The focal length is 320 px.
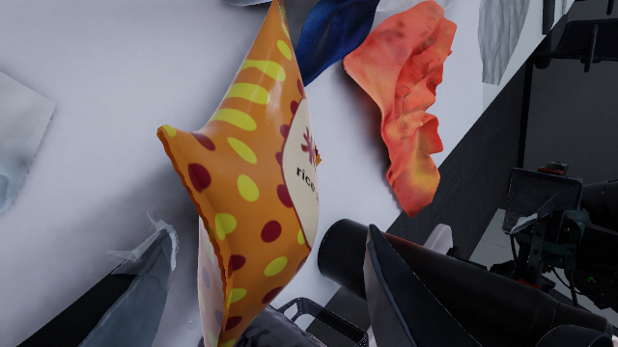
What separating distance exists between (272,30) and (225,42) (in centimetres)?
4.9

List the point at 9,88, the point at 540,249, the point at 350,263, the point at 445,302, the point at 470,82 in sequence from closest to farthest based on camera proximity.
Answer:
the point at 9,88 < the point at 445,302 < the point at 350,263 < the point at 540,249 < the point at 470,82

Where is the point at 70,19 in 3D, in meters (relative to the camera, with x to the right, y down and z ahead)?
(-0.109, -0.070, 0.148)

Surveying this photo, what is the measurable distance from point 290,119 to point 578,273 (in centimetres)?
42.7

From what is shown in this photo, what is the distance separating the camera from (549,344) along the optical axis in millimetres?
157

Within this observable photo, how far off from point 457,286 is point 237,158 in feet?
0.635

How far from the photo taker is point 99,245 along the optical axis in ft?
0.578

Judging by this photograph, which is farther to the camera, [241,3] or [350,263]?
[350,263]

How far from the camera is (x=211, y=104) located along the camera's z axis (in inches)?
8.11

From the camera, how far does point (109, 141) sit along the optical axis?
16.9cm

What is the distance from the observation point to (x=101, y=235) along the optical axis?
0.577 ft

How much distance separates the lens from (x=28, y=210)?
0.496ft

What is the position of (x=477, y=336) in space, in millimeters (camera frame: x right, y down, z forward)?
(113, 109, 217)

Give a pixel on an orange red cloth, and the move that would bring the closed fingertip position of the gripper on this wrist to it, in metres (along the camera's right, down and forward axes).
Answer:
[401,55], offset (0.097, -0.131, 0.186)

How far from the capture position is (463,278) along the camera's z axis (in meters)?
0.238

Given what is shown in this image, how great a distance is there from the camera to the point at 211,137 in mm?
126

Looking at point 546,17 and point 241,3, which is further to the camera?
point 546,17

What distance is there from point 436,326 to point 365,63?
0.265 meters
